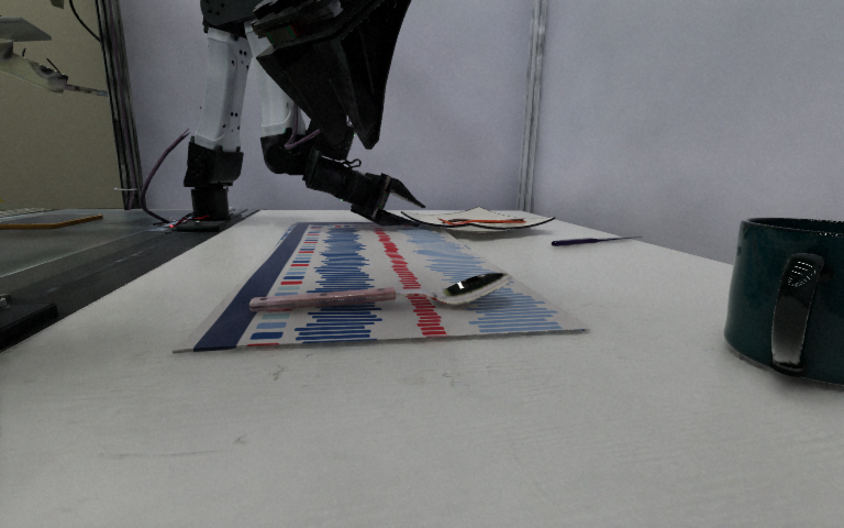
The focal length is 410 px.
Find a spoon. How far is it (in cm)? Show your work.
Location: (477, 285)
Edges: (253, 312), (504, 285)
Apparent size = sqrt((504 - 253)**2 + (312 - 285)**2) = 252 px
True size ~ 20.3 cm
Distance from the camera = focal length * true size / apparent size = 410 * 20.3 / 252 = 33.0 cm
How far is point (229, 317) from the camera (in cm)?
31.2
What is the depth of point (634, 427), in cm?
19.2
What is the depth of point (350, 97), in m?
0.269
